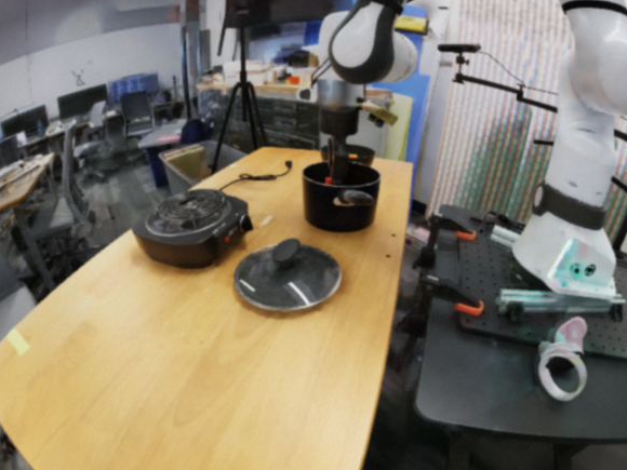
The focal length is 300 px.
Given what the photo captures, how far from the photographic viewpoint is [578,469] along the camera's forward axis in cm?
57.5

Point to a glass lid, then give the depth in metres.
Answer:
(301, 281), 0.436 metres

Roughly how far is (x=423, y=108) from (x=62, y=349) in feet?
6.410

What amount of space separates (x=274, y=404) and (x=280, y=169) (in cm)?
77.3

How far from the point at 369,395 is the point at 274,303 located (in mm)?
180

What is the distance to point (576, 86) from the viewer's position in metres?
0.279

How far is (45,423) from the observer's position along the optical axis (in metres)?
0.221

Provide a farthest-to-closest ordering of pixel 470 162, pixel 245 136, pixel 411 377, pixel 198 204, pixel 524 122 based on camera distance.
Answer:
pixel 245 136, pixel 470 162, pixel 524 122, pixel 411 377, pixel 198 204

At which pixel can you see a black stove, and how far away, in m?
(200, 224), 0.559 m

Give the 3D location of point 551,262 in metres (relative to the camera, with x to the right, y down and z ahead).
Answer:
(0.367, 0.036, 0.368)

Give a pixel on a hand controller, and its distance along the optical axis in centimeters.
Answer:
(565, 347), 27.3 centimeters

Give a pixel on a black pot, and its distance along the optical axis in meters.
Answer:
(323,211), 0.588 meters

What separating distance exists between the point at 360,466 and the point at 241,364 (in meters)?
0.183

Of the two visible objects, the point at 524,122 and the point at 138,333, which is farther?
the point at 524,122

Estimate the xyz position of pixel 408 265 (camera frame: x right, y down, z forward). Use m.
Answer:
(0.564, 0.178, 1.747)

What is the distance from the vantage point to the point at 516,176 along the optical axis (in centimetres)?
138.4

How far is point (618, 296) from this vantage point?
1.155ft

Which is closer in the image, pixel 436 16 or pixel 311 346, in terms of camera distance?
pixel 311 346

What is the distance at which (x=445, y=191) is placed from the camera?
177.9 cm

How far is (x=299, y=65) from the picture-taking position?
6.135ft

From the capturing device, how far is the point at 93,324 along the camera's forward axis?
1.226 feet
